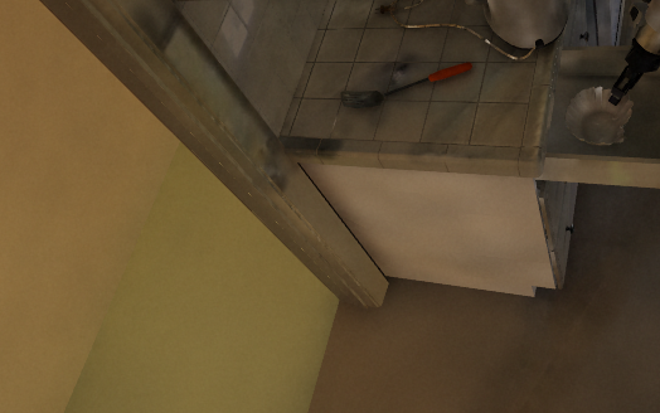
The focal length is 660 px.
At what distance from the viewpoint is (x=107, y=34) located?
1.152m

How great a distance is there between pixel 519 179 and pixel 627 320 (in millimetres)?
828

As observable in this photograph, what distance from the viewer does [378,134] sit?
59.75 inches

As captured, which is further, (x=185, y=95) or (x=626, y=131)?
(x=626, y=131)

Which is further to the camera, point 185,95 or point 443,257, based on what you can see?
point 443,257

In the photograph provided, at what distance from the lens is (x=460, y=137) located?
4.705 feet

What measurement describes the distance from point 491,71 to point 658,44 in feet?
1.176

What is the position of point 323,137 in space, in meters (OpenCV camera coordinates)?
(-0.016, -0.163, 1.571)

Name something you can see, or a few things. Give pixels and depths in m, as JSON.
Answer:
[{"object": "coffee filter", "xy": [593, 118], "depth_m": 1.472}]

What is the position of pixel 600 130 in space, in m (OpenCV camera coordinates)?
(0.605, -0.171, 1.457)

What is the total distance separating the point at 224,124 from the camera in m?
1.379

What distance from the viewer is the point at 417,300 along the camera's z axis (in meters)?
2.281

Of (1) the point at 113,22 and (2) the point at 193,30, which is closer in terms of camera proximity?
(1) the point at 113,22

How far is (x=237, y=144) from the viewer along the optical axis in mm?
1442

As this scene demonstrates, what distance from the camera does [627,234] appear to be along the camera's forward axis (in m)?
2.123

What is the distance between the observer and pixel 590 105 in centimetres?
147.1

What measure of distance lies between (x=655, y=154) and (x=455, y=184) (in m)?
0.449

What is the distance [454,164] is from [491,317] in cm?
90.8
